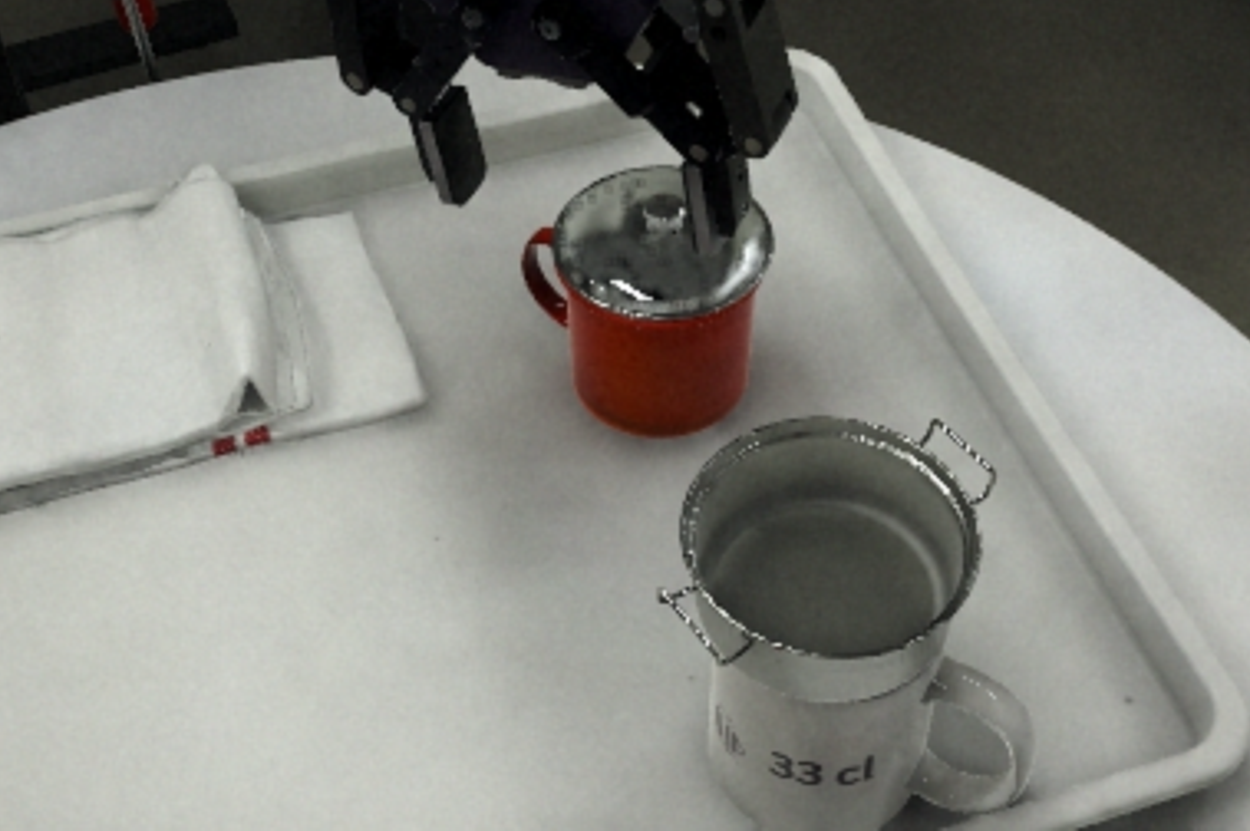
Input: Measure the red mug at x=644, y=390 to the silver pot at x=799, y=591, straight line.
Output: 172 mm
Input: In the real world, how wide is the silver pot?
Output: 99 mm
Input: How far is the white mug at x=832, y=766 from me, looking through this camera?
Output: 677 mm
